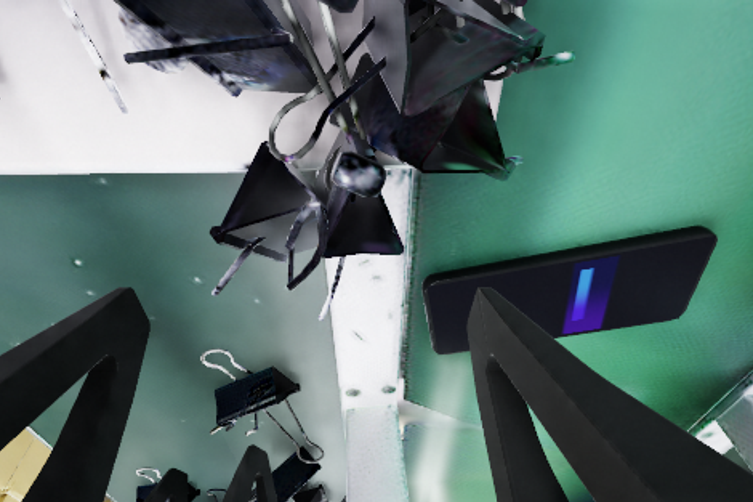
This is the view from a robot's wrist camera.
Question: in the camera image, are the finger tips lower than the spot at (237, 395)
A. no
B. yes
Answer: A. no

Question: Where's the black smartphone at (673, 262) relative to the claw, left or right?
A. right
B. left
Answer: A. right

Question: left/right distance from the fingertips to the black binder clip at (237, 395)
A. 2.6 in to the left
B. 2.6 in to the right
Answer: A. 2.6 in to the left

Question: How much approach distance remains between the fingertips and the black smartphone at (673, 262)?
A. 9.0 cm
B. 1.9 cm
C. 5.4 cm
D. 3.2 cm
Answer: A. 9.0 cm

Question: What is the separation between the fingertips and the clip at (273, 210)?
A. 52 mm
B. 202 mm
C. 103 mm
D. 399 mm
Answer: A. 52 mm

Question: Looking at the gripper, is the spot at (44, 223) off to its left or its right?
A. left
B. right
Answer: A. left

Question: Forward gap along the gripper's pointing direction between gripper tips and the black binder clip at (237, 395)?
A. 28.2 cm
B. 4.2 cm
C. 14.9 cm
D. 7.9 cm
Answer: D. 7.9 cm

